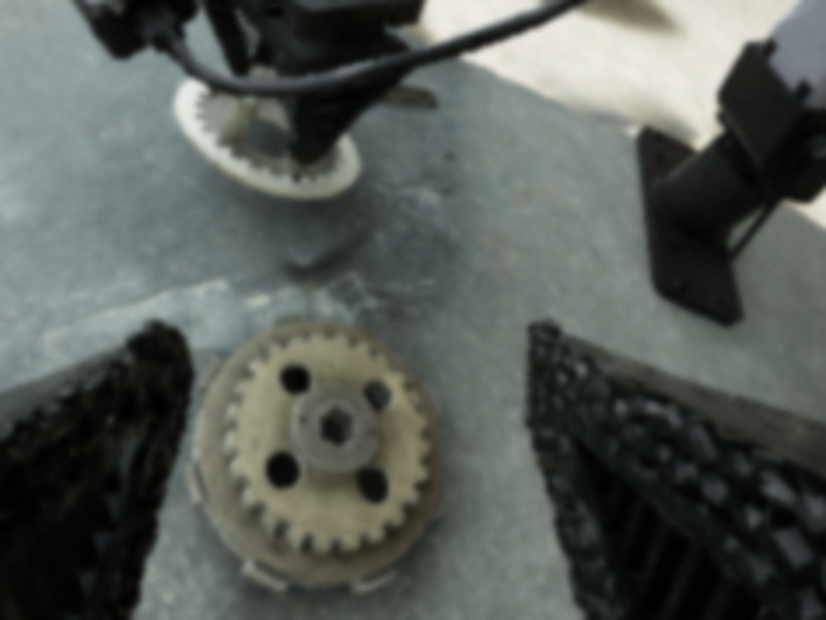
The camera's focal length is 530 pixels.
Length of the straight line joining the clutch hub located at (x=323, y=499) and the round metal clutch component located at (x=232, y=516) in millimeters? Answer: Around 35 millimetres.
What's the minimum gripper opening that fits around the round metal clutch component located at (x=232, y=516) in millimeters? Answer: Around 109 millimetres.
